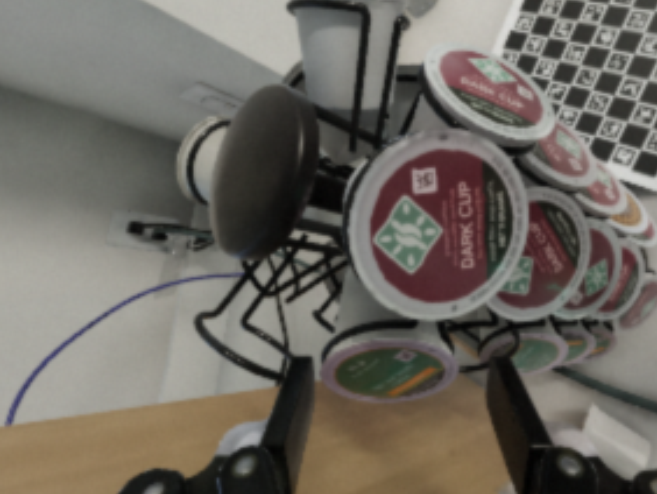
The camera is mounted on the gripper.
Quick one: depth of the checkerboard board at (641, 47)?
28.5 centimeters.
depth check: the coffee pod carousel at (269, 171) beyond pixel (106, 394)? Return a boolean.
False
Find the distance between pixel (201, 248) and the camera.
81.5 centimeters.
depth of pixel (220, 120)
20.2 centimeters.
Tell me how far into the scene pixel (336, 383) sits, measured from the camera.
14.5 centimeters.
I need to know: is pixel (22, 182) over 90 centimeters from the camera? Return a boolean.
False
